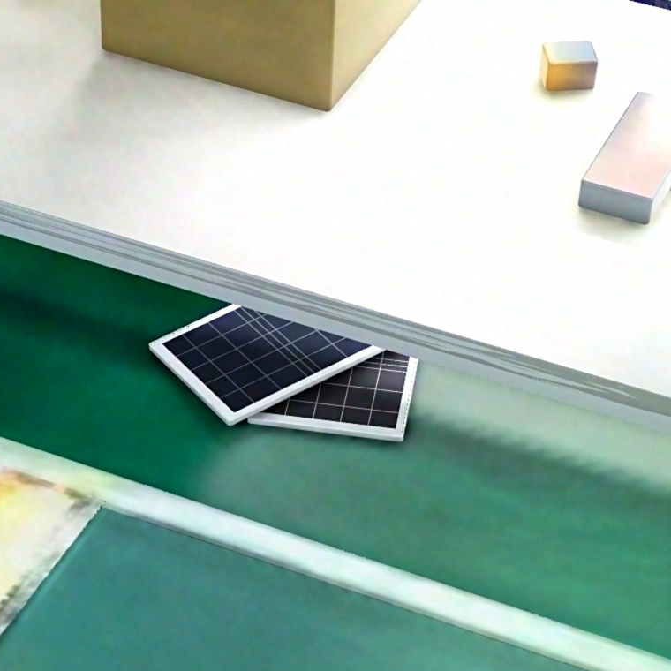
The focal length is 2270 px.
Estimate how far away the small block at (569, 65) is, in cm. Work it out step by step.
Real size ≈ 5.4 cm
Edge pixels: (539, 65), (597, 65)
Size in pixels = 597 - 539 = 58 px
Depth = focal length × real size / size in pixels = 2270 × 5.4 / 58 = 211.3 cm
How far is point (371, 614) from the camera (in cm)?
212.7
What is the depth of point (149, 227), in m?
1.86
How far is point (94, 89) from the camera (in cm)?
200.8
